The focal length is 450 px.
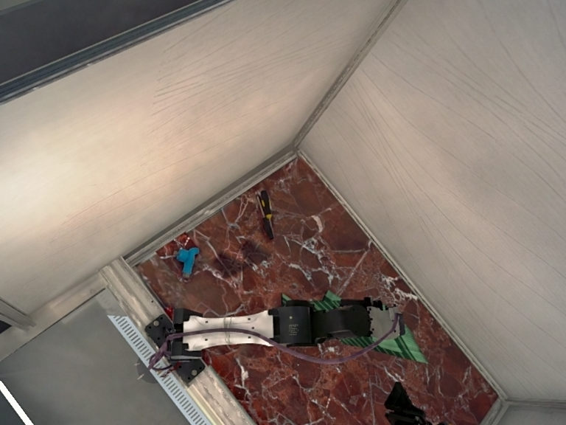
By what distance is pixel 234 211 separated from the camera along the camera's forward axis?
1493mm

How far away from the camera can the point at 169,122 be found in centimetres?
78.0

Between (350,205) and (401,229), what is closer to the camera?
(401,229)

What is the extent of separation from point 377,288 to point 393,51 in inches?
31.19

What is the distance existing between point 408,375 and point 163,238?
0.915 meters

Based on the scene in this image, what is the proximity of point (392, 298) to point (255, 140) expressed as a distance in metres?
0.736

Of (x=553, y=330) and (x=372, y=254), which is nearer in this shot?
(x=553, y=330)

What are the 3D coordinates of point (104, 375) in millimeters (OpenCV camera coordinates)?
(-481, 437, 1212)

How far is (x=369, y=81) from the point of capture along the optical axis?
1.274 meters

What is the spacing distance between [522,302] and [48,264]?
126.0cm

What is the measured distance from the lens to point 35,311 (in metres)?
1.207

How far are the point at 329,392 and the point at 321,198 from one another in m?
0.645

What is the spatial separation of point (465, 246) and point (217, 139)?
0.815m

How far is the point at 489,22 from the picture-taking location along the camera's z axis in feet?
3.096

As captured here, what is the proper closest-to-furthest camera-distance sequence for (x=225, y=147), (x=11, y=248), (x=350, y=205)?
(x=11, y=248)
(x=225, y=147)
(x=350, y=205)

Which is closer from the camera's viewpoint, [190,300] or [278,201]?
[190,300]

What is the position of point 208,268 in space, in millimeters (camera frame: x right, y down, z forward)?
(-231, 173, 1403)

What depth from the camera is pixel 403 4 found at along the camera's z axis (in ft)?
3.436

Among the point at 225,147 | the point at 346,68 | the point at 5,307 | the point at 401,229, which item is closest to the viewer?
the point at 5,307

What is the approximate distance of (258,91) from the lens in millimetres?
959

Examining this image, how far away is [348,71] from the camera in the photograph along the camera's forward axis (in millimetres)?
1303

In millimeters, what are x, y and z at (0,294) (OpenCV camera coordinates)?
(-572, 165, 912)

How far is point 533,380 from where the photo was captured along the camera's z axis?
1.472m
